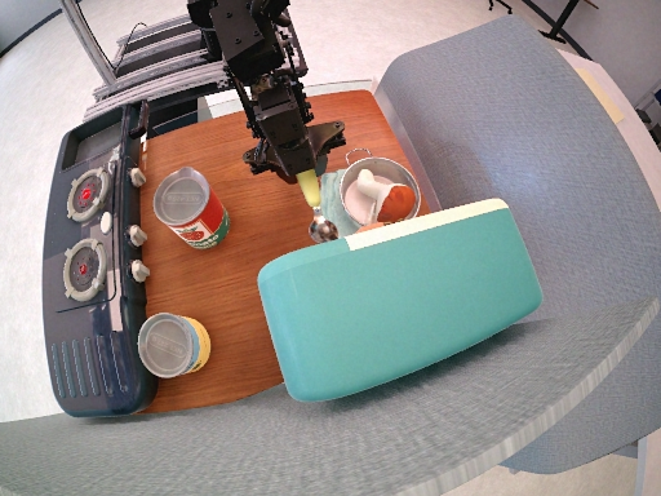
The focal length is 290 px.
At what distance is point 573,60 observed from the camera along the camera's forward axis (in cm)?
57.5

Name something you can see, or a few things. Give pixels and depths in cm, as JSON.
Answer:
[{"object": "tomato can", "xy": [204, 222], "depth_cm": 28.3}, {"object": "dark blue toy stove", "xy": [102, 342], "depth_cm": 24.8}, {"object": "teal toy oven", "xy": [345, 323], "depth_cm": 17.1}, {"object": "toy food", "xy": [398, 198], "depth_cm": 31.5}]

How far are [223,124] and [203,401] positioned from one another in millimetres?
387

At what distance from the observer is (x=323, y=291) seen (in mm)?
176

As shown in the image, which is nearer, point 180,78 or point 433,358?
point 433,358

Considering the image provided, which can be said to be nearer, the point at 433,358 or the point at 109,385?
the point at 433,358

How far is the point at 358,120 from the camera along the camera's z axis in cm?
41.5

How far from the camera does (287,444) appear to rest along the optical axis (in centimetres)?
13.2

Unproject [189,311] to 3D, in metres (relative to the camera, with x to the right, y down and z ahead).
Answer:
(-0.169, 0.076, 0.313)

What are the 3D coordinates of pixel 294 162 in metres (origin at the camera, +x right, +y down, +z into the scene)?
(-0.029, -0.071, 0.233)

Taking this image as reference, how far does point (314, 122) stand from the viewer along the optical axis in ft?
1.342

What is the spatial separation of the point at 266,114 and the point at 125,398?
319 mm

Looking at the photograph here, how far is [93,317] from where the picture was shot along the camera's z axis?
257 millimetres

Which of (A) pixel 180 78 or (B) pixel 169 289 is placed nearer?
(B) pixel 169 289

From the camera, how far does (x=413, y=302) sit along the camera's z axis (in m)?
0.176

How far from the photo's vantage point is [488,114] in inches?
14.77

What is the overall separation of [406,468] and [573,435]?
1.380ft

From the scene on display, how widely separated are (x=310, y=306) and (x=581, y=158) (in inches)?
16.79
